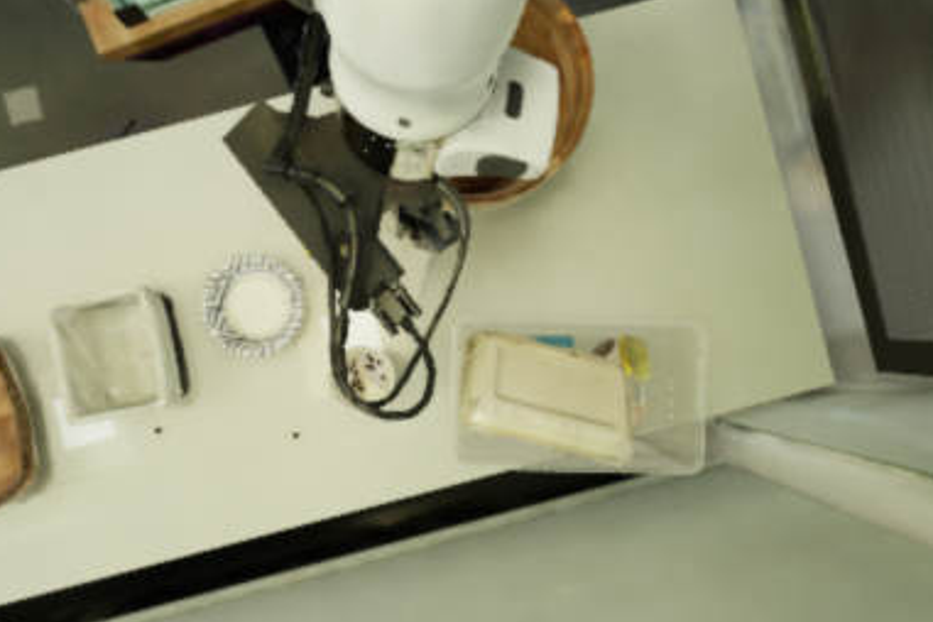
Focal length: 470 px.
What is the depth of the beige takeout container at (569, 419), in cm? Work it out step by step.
Real span ≈ 22.5 cm
Opposite edges: (460, 373), (631, 416)
Span in pixels = √((631 − 460)² + (416 − 373)²) = 176 px
Depth = focal length × real span / span in pixels = 470 × 22.5 / 176 = 60.1 cm
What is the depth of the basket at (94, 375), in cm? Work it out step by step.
Real span ≈ 17.1 cm
Opposite edges: (105, 291), (130, 413)
Span in pixels = √((130 − 105)² + (413 − 291)²) = 125 px
Depth = focal length × real span / span in pixels = 470 × 17.1 / 125 = 64.3 cm
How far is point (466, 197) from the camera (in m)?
0.59
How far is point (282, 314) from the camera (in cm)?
73.6
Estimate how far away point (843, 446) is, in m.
0.54
